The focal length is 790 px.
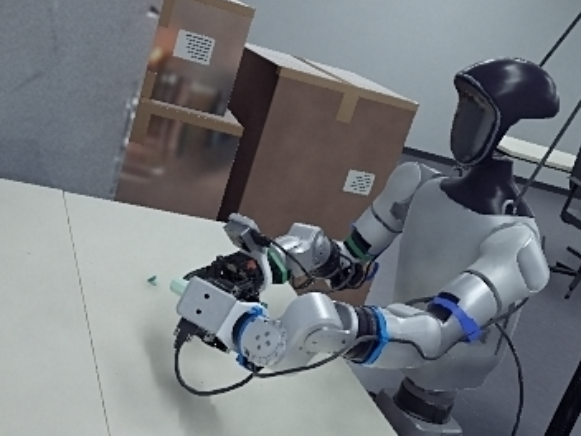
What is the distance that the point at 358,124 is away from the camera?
2.458m

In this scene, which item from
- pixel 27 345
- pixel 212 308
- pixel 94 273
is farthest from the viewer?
pixel 94 273

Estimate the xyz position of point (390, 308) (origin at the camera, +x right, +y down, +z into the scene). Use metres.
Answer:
(0.121, 0.109, 0.957)

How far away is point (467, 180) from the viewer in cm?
113.8

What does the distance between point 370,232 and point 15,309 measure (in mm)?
561

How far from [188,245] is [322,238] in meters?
0.380

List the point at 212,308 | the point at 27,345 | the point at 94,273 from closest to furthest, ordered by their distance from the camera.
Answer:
1. the point at 212,308
2. the point at 27,345
3. the point at 94,273

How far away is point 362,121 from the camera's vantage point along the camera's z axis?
2.458 metres

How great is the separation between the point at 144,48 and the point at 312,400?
3.248 ft

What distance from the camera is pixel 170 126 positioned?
2117mm

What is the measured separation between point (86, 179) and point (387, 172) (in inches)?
42.71

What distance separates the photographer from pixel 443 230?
1109 mm

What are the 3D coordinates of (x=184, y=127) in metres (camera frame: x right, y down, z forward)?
(-0.283, -0.238, 2.127)

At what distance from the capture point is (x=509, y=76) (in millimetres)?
1039

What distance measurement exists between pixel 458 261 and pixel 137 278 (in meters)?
0.522

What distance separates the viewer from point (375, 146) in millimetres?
2514

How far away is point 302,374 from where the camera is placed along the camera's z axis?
114.6cm

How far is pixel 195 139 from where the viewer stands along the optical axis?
84.48 inches

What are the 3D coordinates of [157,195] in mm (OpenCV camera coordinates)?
(-362, -60, 2173)

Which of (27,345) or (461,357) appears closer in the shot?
(27,345)

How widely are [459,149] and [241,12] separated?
46.62 inches

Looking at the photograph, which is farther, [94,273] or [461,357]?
[94,273]
